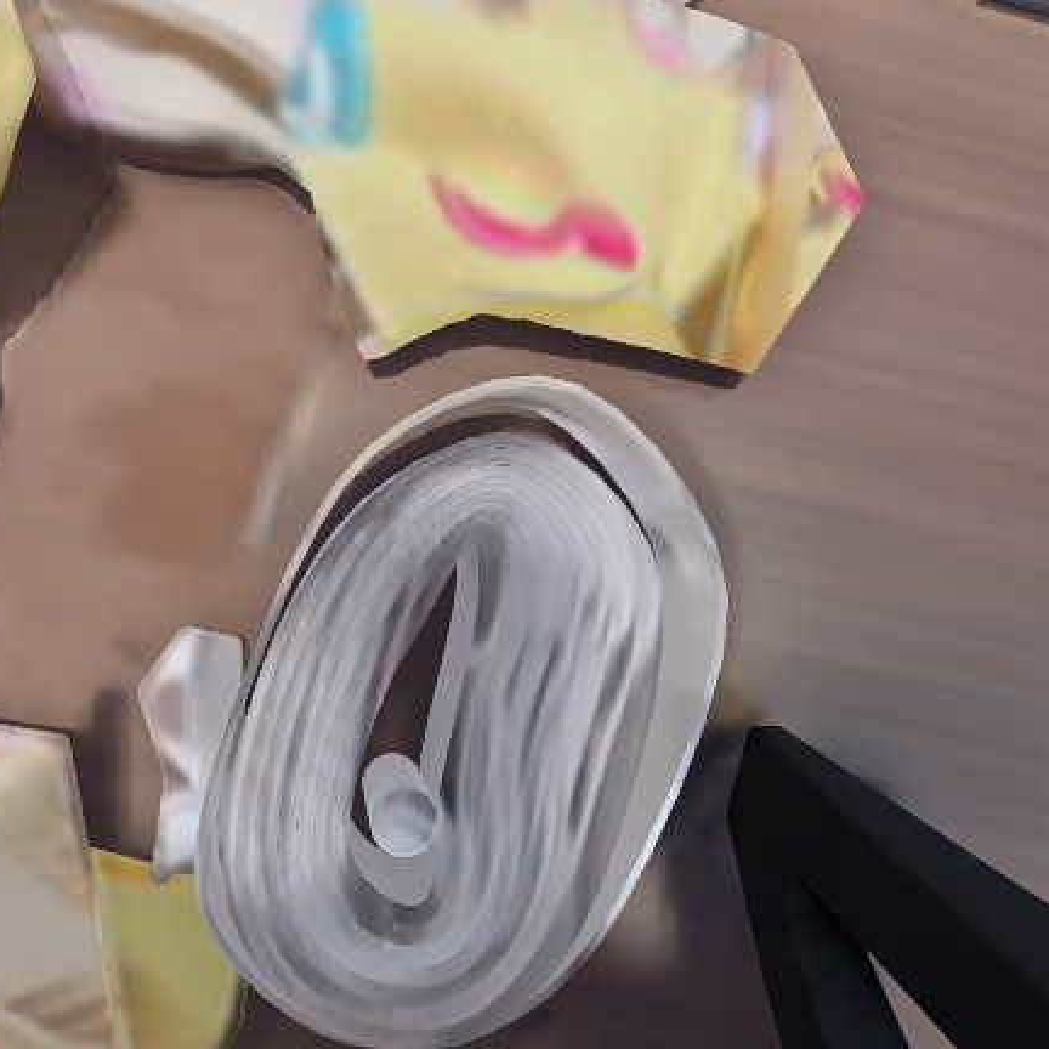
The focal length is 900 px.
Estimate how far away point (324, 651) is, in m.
0.14
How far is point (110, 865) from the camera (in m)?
0.15
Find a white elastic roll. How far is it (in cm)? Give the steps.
Location: (416, 943)
Opposite edges: (223, 951), (691, 495)
Span in the image = sqrt((691 - 223)**2 + (951 - 495)**2) = 653 px
Actual span ~ 10.1 cm
Distance from the camera = focal length * actual span / span in the image = 900 * 10.1 / 653 = 13.9 cm
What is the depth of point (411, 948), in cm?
13.9
